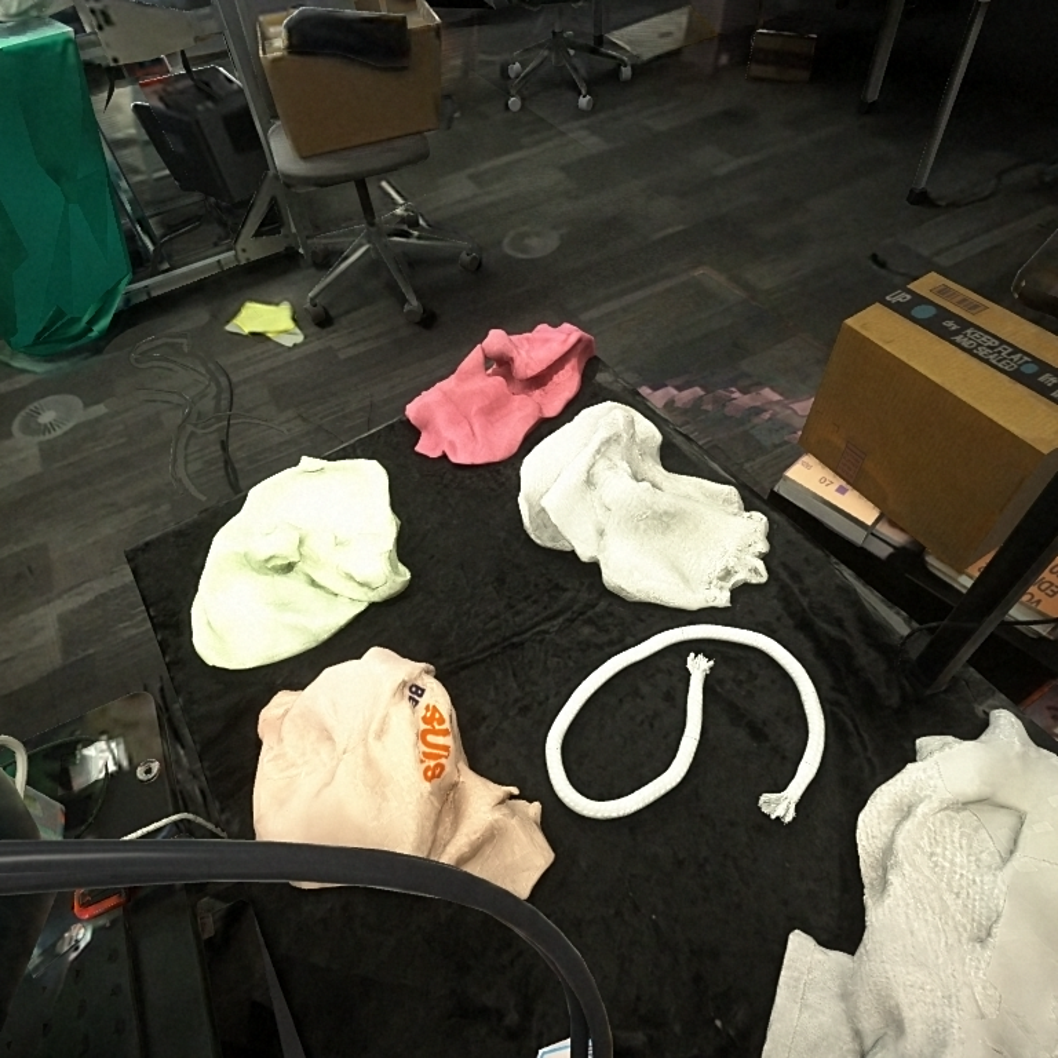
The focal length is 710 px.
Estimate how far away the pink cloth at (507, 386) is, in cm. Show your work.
Actual size ≈ 24.1 cm
Edge pixels: (430, 457), (575, 326)
Size in the image = sqrt((575 - 430)^2 + (457 - 326)^2) = 195 px
Depth = focal length * actual size / size in the image = 710 * 24.1 / 195 = 87.7 cm
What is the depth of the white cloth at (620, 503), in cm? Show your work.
Actual size ≈ 24.4 cm
Edge pixels: (541, 442), (729, 589)
Size in the image = sqrt((729 - 541)^2 + (589 - 442)^2) = 239 px
Depth = focal length * actual size / size in the image = 710 * 24.4 / 239 = 72.5 cm
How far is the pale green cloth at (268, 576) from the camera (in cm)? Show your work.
Actual size ≈ 22.9 cm
Edge pixels: (193, 626), (389, 499)
Size in the image = sqrt((389 - 193)^2 + (626 - 499)^2) = 234 px
Depth = focal length * actual size / size in the image = 710 * 22.9 / 234 = 69.5 cm
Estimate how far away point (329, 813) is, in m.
0.53
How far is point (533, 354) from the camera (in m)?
0.82
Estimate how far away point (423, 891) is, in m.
0.12
